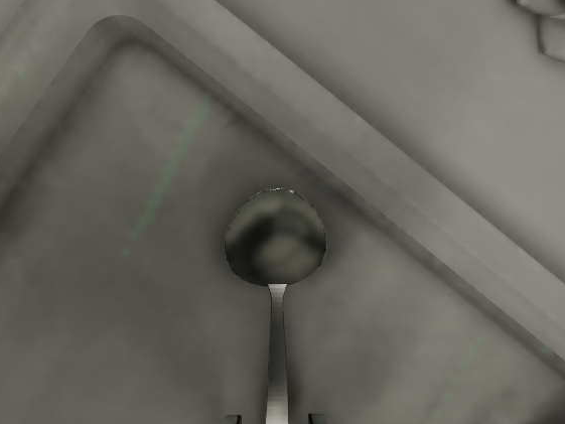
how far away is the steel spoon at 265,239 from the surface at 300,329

4.3 centimeters

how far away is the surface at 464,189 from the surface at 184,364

13.7 centimeters

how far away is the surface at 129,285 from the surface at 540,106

18.4 centimeters

